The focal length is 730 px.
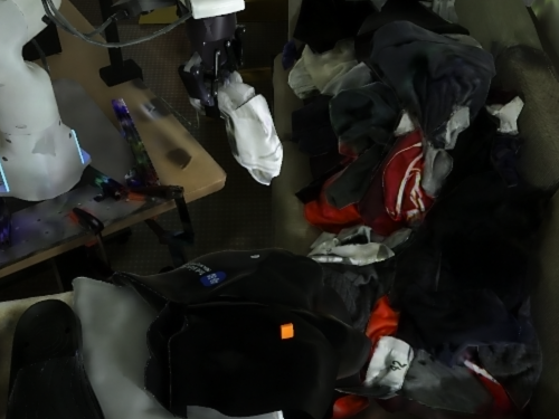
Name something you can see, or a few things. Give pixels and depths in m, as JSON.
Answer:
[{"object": "red clothing", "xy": [398, 187], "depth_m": 1.764}, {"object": "dark clothing", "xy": [411, 58], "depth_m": 1.903}, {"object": "black garment", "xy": [231, 349], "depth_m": 0.939}]

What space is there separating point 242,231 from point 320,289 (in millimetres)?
1460

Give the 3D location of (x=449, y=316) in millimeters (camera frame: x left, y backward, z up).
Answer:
(-357, -1528, -225)

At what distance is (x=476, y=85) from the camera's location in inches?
68.95

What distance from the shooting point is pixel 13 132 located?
1.25m

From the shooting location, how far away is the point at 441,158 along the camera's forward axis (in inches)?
68.02

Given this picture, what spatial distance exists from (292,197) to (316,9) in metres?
0.76

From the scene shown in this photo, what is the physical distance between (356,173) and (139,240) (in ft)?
3.35

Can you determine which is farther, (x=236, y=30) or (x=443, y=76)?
(x=443, y=76)

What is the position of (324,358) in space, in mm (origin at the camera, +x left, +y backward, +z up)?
(-60, -968, -197)

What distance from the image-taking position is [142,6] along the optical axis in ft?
3.03

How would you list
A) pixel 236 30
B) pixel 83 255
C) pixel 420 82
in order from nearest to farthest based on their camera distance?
pixel 236 30 → pixel 83 255 → pixel 420 82

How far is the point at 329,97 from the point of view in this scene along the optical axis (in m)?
2.14

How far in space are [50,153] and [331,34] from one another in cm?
127.9

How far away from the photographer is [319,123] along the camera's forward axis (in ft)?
6.91

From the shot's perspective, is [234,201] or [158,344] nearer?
[158,344]

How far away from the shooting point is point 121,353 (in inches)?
37.12

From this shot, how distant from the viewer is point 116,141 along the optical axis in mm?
1542
